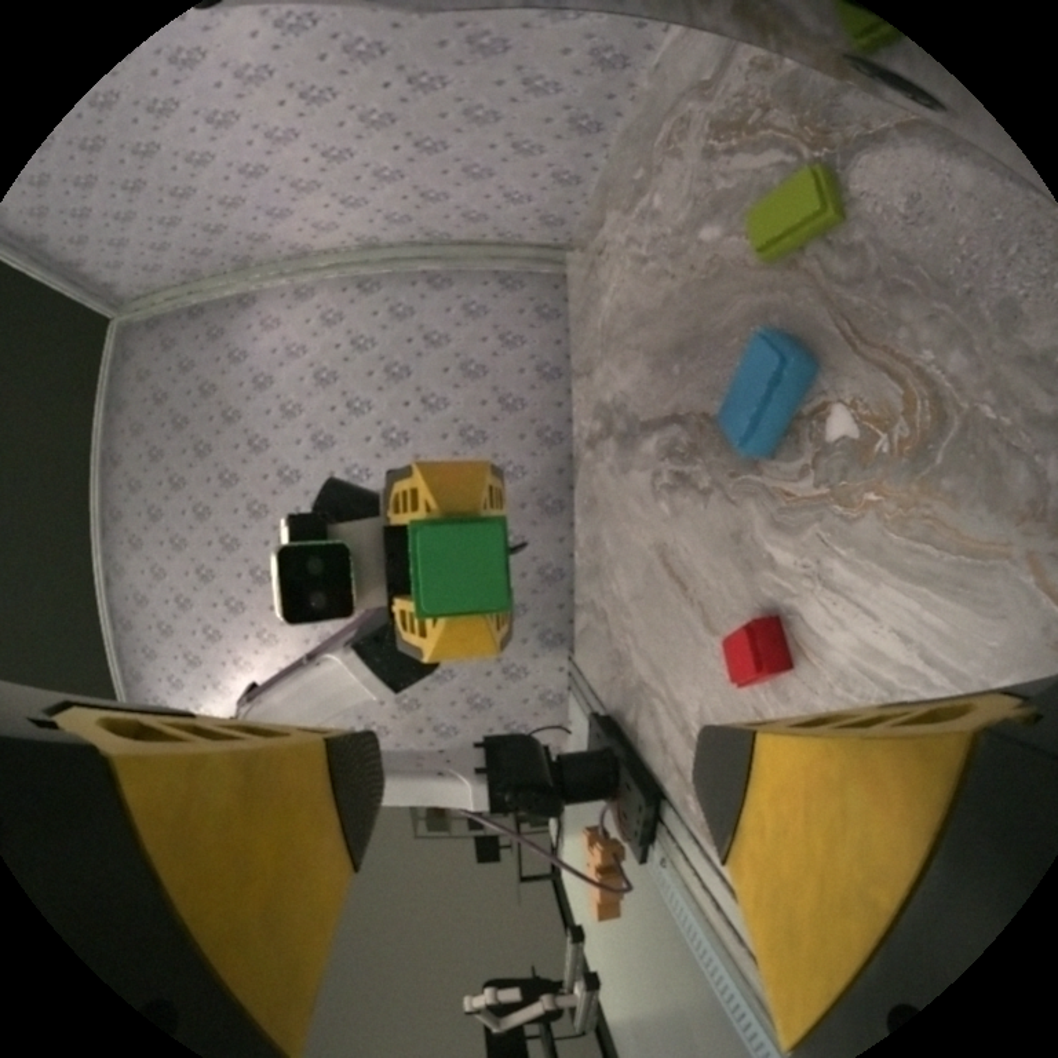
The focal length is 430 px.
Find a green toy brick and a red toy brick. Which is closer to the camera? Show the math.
Green toy brick: at (480, 553), depth: about 12.9 cm
Red toy brick: at (748, 666), depth: about 19.3 cm
Depths: 12.9 < 19.3
Closer: green toy brick
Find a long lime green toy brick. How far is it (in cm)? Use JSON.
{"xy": [785, 226], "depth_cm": 14.5}
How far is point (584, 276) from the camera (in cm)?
54.8
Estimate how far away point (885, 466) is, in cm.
13.1
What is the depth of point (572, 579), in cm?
72.9
